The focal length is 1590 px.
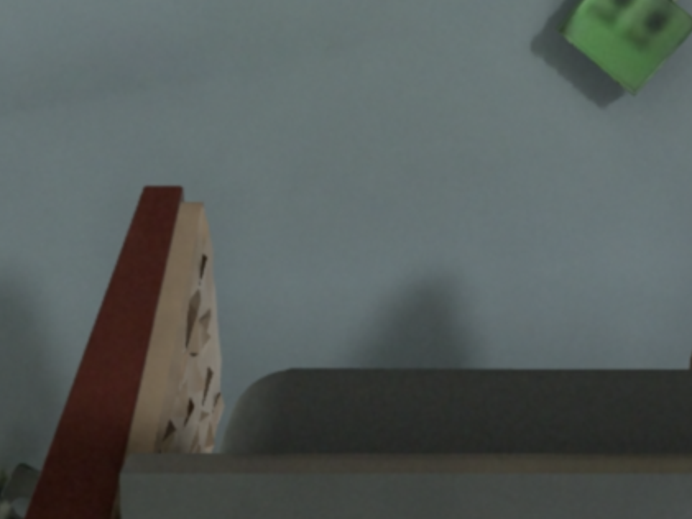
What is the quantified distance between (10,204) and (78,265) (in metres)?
0.012

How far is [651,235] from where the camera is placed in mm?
201

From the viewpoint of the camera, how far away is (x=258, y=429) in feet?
0.206

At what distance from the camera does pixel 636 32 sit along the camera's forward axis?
18.9 centimetres

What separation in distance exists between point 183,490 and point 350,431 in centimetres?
1.0

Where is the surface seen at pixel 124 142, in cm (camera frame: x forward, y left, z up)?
(20.3, 2.8, 1.5)

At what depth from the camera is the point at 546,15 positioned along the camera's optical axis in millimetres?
197

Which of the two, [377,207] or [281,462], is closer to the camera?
[281,462]

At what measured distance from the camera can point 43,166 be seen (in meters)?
0.204

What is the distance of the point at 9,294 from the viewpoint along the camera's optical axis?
0.207 m

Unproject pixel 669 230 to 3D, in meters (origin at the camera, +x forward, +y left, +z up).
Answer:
(0.201, -0.041, 0.004)

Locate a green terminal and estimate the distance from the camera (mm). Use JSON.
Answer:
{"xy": [638, 12], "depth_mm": 189}

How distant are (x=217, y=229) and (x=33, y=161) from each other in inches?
0.98

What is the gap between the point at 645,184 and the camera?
20.0 cm

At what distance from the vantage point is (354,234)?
0.203m

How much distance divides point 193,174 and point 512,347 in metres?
0.046
